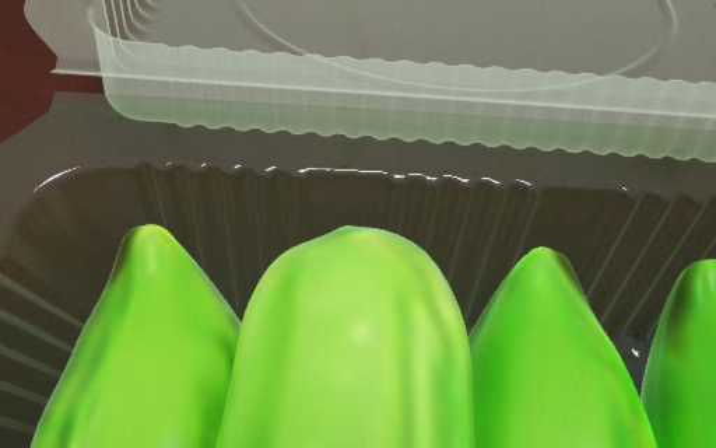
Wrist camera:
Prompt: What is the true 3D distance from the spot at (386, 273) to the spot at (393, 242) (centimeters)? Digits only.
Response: 1.0

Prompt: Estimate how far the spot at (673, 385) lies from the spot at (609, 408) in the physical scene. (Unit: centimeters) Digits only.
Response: 2.0

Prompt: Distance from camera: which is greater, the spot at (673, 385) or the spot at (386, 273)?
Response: spot at (673, 385)

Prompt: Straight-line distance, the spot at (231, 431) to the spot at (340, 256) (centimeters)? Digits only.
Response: 3.7

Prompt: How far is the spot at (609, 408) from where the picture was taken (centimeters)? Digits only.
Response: 14.9

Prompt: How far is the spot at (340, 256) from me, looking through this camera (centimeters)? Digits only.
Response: 13.8

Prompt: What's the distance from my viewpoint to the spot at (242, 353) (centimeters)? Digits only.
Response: 13.7

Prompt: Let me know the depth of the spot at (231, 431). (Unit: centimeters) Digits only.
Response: 12.7

